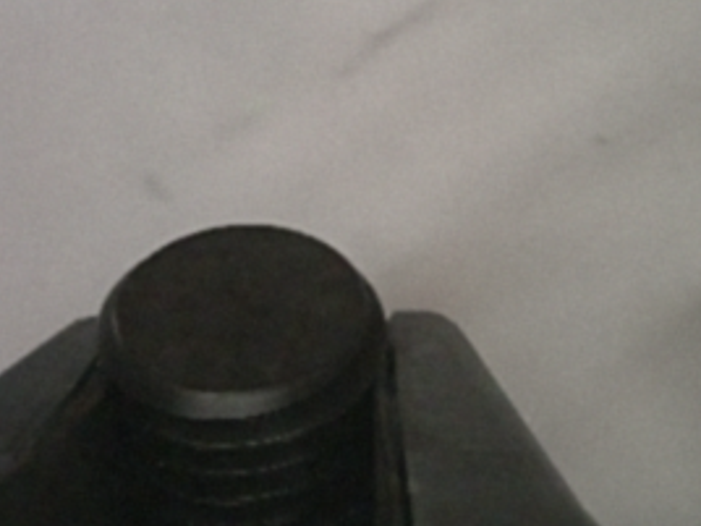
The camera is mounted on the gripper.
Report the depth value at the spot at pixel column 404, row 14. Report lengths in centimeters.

16.3

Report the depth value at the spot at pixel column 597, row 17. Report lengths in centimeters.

16.1

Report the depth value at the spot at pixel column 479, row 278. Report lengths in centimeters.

13.7

